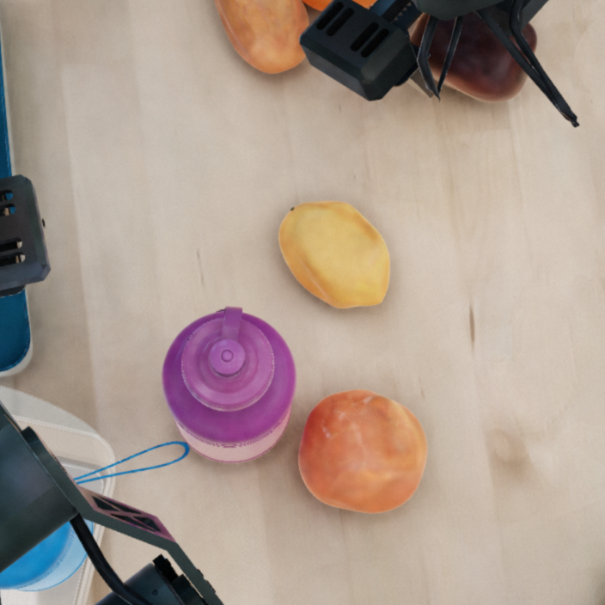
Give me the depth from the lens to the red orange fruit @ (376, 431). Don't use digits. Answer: Nine hundred twenty-eight millimetres
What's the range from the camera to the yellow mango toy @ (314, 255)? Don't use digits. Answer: Nine hundred sixty-one millimetres
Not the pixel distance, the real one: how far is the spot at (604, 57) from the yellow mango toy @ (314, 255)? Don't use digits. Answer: Two hundred forty-three millimetres
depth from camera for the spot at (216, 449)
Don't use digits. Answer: Nine hundred eight millimetres
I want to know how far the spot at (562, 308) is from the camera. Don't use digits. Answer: One thousand eleven millimetres
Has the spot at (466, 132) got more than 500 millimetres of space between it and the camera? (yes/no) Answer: Yes
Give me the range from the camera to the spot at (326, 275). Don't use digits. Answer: Nine hundred sixty-two millimetres
